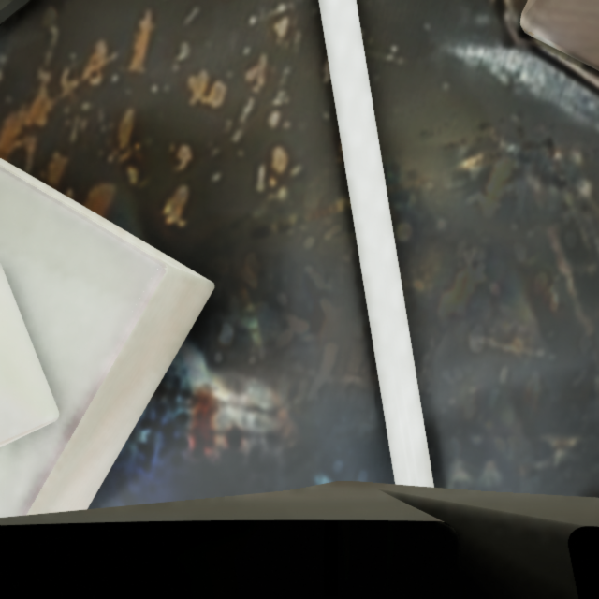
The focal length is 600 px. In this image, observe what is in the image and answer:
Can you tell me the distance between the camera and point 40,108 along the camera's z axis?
0.579 feet

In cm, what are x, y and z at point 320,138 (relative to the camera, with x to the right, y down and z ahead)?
(0.6, -4.7, 17.5)

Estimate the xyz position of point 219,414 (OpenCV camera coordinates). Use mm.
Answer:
(-23, 33, 173)

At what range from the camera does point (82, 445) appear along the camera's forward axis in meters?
0.121

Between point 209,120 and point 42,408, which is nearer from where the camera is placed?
point 42,408

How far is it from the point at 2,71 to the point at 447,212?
0.137 metres

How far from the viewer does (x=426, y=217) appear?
0.174 meters

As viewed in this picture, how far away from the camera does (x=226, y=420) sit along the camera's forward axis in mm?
173

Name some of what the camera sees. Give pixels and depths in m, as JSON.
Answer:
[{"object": "white glue stick", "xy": [398, 354], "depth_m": 0.163}]

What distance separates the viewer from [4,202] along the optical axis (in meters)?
0.110

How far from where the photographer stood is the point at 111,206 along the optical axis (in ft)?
0.575

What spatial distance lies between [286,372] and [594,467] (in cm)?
9.2

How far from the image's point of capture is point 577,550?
3.4cm

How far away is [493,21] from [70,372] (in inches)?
5.96

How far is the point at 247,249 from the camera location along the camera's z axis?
0.175 metres

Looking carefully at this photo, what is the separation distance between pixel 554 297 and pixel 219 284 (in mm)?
96

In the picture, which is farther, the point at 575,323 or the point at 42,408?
the point at 575,323

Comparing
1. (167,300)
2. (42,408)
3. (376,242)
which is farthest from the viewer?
(376,242)
